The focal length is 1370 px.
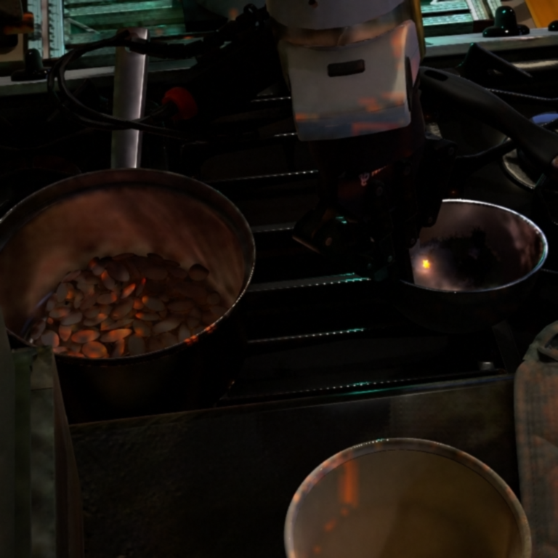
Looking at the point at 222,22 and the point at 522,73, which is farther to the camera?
the point at 222,22

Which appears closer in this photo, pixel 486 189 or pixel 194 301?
pixel 194 301

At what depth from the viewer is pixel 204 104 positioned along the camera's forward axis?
2.758 feet

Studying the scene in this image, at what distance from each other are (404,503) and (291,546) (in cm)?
8.4

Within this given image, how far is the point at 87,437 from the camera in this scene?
76.1cm

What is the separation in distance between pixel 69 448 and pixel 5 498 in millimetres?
130

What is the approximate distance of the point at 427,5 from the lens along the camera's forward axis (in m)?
1.476

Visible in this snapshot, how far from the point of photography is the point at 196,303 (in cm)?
97.4

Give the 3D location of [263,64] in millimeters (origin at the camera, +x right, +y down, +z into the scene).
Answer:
(-10, -132, 841)

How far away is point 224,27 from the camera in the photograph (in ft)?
2.834

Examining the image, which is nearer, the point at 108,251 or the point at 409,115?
the point at 409,115

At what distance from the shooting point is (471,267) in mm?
1007

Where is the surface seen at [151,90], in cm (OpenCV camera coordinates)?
(-11.8, -17.4, 127.1)

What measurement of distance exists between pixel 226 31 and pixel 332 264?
287 mm

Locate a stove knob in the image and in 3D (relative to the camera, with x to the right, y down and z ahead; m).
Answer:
[504, 16], at (0.221, -0.257, 1.345)

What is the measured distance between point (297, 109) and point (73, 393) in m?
0.244

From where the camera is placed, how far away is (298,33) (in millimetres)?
773

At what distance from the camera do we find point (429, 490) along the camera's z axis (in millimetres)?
680
